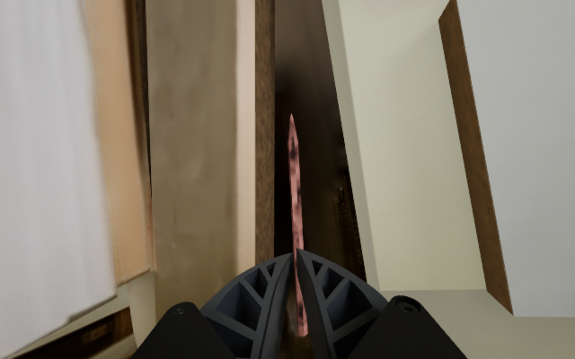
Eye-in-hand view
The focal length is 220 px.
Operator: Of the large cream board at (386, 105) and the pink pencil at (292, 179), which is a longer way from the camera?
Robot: The pink pencil.
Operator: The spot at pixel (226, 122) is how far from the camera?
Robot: 10.4 centimetres.
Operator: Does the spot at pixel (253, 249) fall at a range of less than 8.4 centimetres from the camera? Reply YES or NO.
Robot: NO.
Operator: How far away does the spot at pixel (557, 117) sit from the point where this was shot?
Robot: 7.4 centimetres.
